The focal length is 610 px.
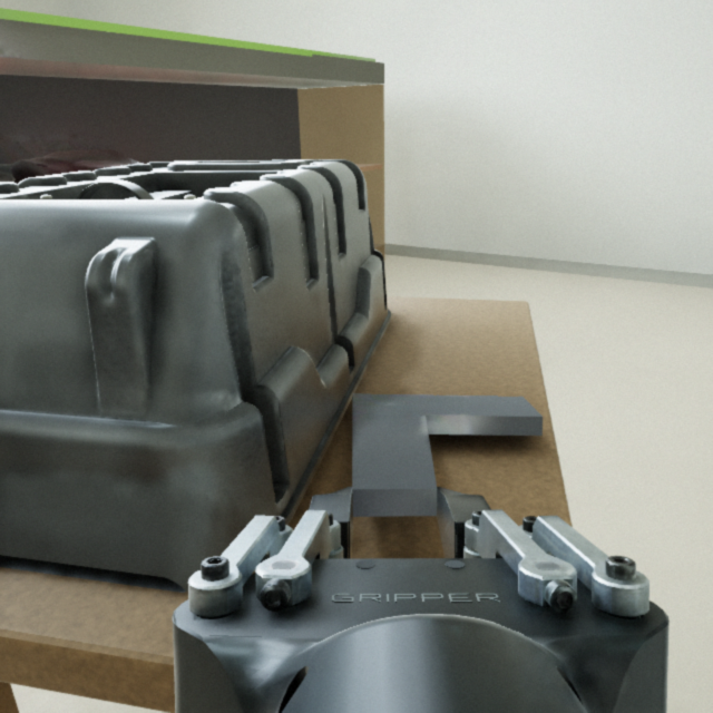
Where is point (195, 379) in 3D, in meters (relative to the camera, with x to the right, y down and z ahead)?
(-0.059, 0.008, 0.224)

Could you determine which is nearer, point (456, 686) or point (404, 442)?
point (456, 686)

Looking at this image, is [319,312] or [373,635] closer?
[373,635]

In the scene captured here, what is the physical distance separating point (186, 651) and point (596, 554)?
83mm

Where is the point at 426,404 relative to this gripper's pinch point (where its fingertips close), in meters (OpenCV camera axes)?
(0.024, -0.026, 0.099)

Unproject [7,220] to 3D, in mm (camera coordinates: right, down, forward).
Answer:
(-140, -55, 243)

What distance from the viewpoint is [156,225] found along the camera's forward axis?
229 millimetres

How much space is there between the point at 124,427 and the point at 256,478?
5.4 centimetres

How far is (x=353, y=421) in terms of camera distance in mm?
298

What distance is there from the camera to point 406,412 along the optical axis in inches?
12.38

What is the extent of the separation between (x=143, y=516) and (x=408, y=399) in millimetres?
165

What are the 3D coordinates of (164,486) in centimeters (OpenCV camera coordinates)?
(-7.0, 4.8, 22.3)

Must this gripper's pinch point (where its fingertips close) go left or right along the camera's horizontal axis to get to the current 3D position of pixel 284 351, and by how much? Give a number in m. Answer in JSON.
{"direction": "left", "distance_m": 0.048}

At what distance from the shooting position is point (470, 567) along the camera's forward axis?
13.4 cm

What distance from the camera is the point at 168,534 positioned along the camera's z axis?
22.2 centimetres

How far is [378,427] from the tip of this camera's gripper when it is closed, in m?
0.060

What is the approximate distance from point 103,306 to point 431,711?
0.186 meters

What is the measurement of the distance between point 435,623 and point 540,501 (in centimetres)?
20.0

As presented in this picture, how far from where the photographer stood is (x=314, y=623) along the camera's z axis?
0.111 metres

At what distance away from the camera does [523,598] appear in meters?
0.120

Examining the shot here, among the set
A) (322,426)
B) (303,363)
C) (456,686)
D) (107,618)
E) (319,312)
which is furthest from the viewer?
(319,312)

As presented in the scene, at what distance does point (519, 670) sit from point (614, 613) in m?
0.042

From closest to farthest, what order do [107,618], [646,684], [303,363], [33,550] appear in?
[646,684] → [107,618] → [33,550] → [303,363]

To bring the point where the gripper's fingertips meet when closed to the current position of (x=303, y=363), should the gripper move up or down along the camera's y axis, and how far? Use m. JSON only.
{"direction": "up", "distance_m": 0.049}

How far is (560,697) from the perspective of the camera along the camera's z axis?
0.077 m

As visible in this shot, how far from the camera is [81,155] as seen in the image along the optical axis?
186.2 centimetres
